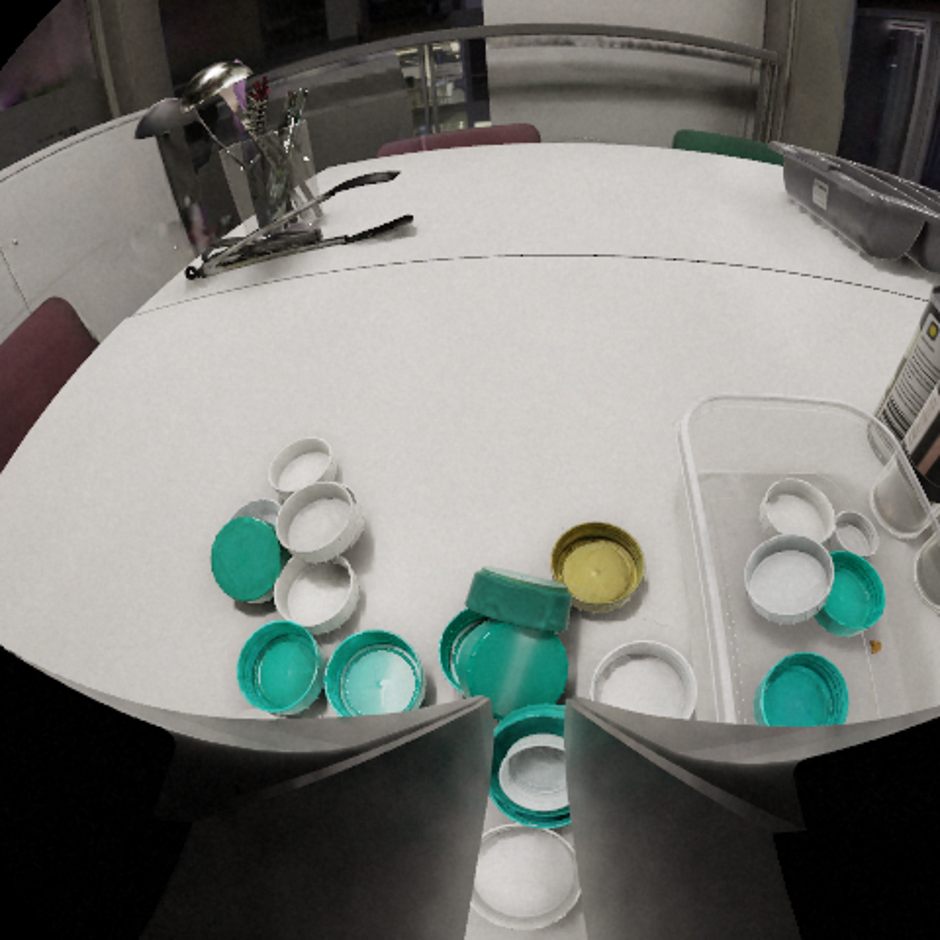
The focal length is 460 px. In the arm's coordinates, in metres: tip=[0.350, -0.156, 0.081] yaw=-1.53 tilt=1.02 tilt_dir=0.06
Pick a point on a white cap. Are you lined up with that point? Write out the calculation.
White cap: at (801, 564)
Where the gripper would land if lowered straight down: (538, 750)
Gap right in the picture ≈ 0.118 m
Gap up in the picture ≈ 0.069 m
Picture right, in the arm's axes = (cos(yaw), sin(yaw)) = (cos(-1.53), sin(-1.53)) = (0.041, -0.999)
Picture up, in the arm's axes = (-sin(yaw), cos(yaw)) = (0.999, 0.041)
Move = gap right × picture right + gap up × picture up = 0.118 × (0.041, -0.999) + 0.069 × (0.999, 0.041) = (0.074, -0.115) m
Goal = tip + move = (0.350, -0.156) + (0.074, -0.115) = (0.424, -0.271) m
Length of the move = √(0.074² + (-0.115)²) = 0.137 m
Lined up (within 0.02 m)? 0.137 ≥ 0.02, so no
